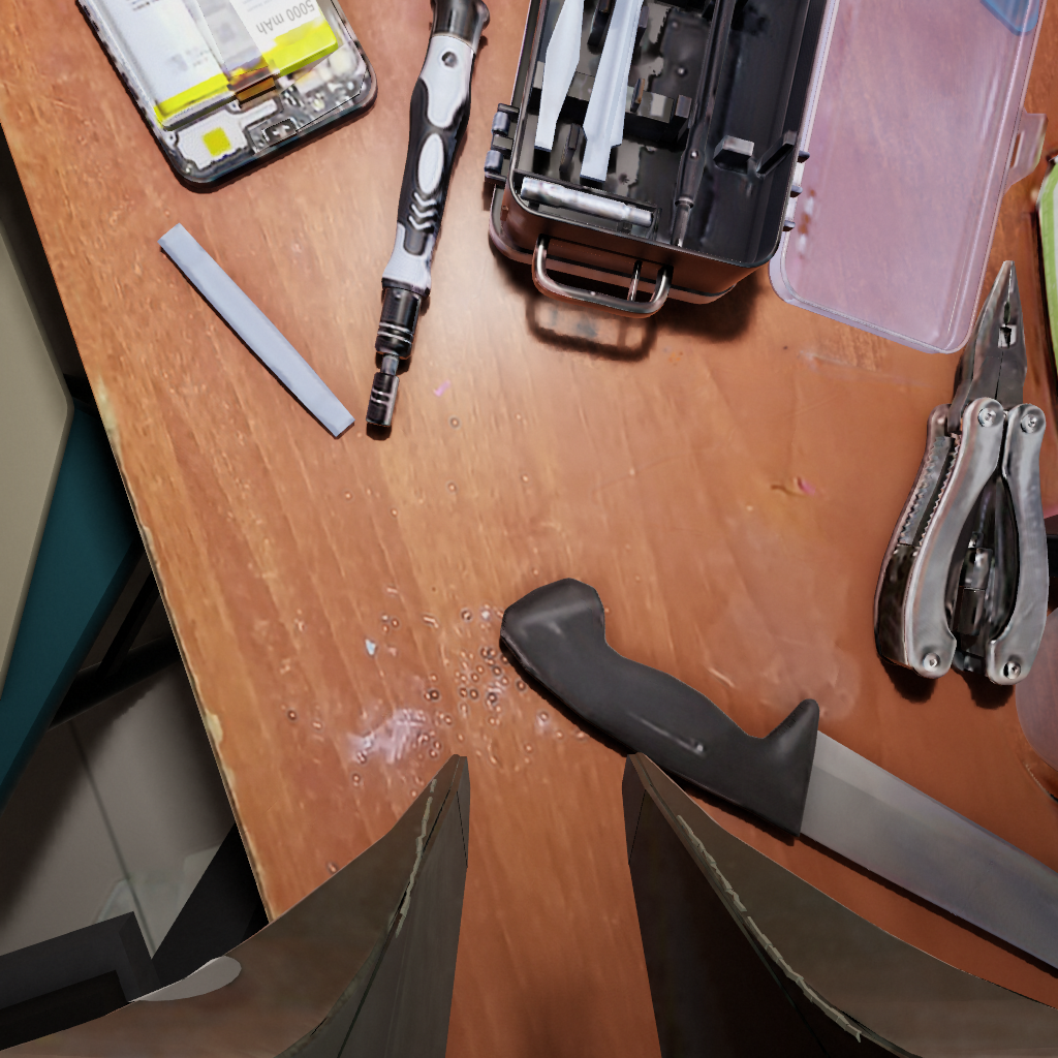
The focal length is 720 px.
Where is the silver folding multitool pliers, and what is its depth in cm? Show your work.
Location: (956, 495)
Endpoints: (954, 668), (988, 294)
Span in pixels = sqrt((988 - 954)^2 + (668 - 294)^2) = 376 px
Real span: about 14.2 cm
Distance = focal length * real span / span in pixels = 720 * 14.2 / 376 = 27.2 cm
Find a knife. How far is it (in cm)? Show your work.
Location: (800, 799)
Endpoints: (765, 820), (819, 716)
Span in pixels = sqrt((819 - 765)^2 + (820 - 716)^2) = 117 px
Real span: about 4.3 cm
Distance = focal length * real span / span in pixels = 720 * 4.3 / 117 = 26.5 cm
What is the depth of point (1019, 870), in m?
0.284
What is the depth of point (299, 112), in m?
0.236
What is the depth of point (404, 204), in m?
0.234
